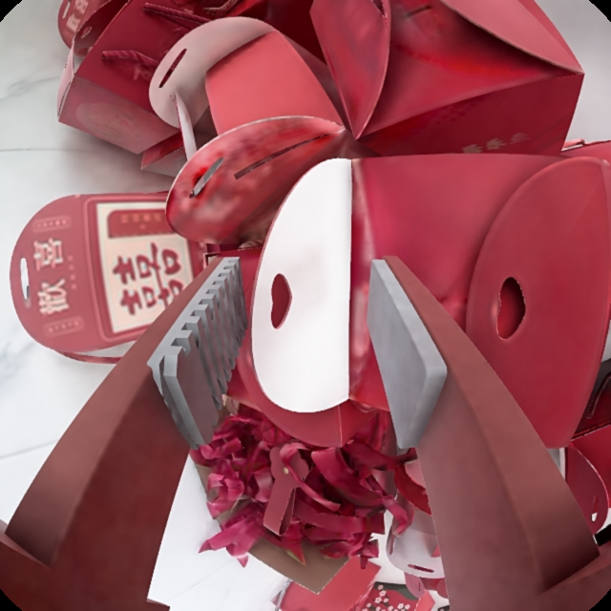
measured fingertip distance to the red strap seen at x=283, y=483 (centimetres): 19
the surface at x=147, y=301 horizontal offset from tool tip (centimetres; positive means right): -10
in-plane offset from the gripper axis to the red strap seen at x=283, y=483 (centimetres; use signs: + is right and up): [-2, -19]
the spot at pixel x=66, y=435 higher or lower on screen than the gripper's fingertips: lower
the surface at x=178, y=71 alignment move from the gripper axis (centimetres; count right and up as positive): [-7, 9]
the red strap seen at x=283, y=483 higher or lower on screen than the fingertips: lower
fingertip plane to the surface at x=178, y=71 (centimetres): 9
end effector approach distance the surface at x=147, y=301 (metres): 0.07
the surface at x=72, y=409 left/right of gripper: left
